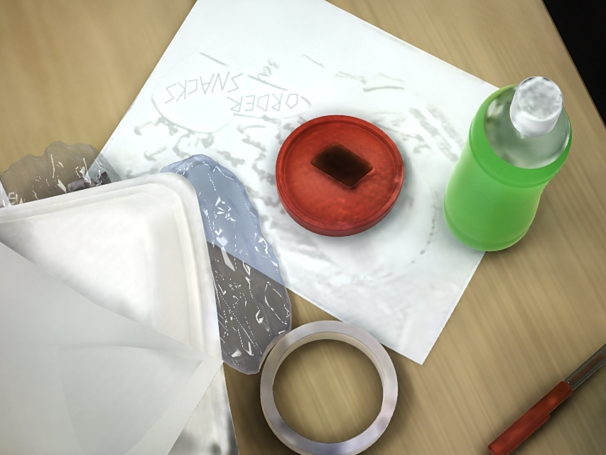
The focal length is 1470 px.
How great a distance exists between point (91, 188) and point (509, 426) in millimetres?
331

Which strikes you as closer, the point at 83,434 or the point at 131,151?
the point at 83,434

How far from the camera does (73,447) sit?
0.898 metres

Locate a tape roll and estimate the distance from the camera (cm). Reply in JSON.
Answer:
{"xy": [358, 446], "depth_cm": 99.2}

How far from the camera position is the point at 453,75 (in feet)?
3.617

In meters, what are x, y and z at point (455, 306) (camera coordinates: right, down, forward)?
(0.108, 0.056, 1.044)

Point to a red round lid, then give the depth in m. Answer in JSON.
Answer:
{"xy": [366, 169], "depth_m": 1.063}

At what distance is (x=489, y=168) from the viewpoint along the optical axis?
0.920 m

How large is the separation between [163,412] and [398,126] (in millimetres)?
312

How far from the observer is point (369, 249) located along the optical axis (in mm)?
1057

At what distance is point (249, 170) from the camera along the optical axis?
107.3 centimetres

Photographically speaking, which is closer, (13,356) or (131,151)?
(13,356)

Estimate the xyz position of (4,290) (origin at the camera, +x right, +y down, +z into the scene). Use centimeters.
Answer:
(-19.0, 4.0, 93.2)

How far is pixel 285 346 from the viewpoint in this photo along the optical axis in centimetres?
101.2

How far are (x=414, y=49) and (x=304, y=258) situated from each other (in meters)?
0.185

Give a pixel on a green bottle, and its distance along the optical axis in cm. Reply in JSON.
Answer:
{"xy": [522, 165], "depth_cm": 90.2}

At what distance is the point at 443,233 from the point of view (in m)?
1.063

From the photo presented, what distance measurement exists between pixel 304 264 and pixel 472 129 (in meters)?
0.186

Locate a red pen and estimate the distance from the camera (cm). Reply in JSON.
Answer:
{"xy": [596, 360], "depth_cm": 102.5}

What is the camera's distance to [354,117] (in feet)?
3.536
